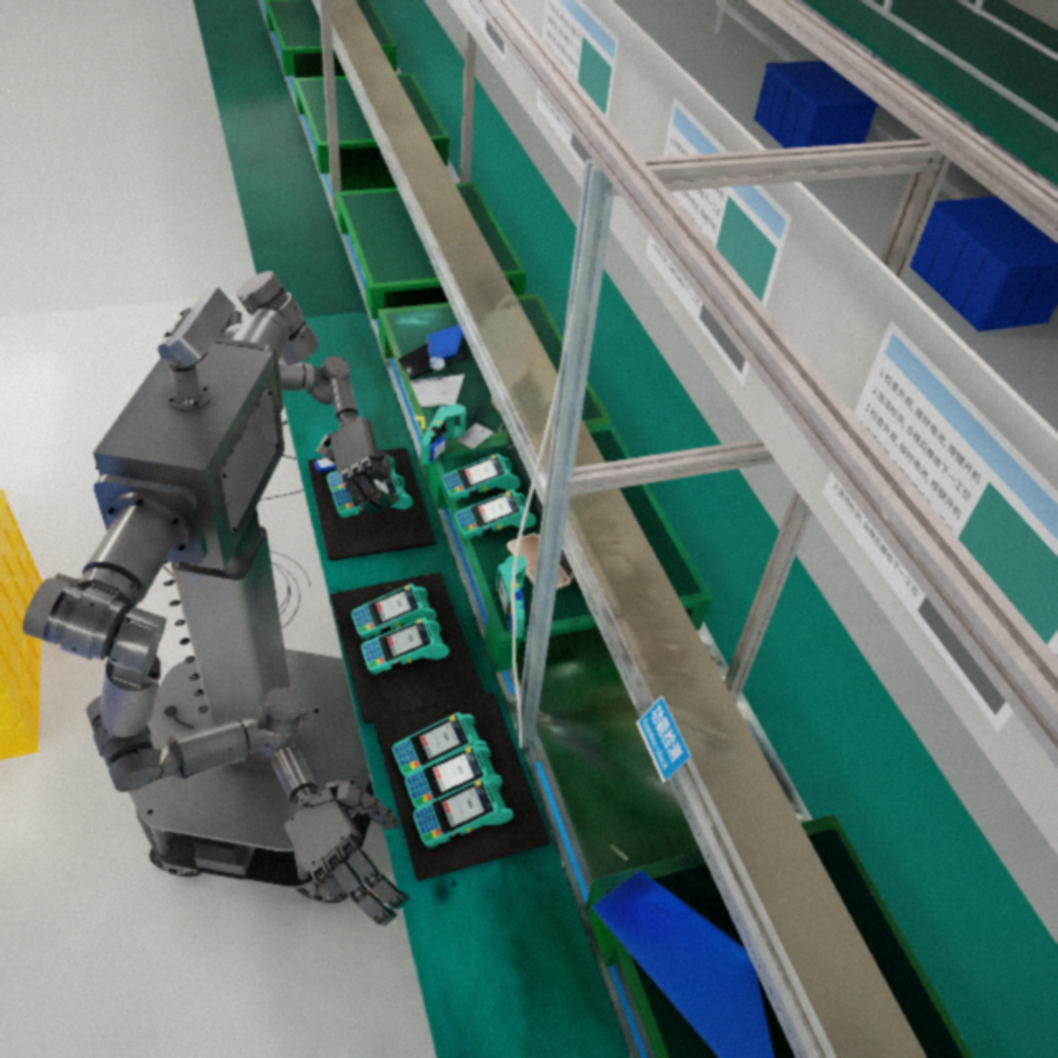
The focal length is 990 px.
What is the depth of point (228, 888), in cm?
246.0
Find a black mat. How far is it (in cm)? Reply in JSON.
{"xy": [445, 671], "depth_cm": 208.9}
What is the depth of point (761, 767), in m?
1.764
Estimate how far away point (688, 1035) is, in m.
1.523
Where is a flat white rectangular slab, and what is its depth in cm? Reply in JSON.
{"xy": [448, 387], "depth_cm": 260.1}
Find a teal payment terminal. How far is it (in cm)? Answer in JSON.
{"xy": [395, 605], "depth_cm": 214.7}
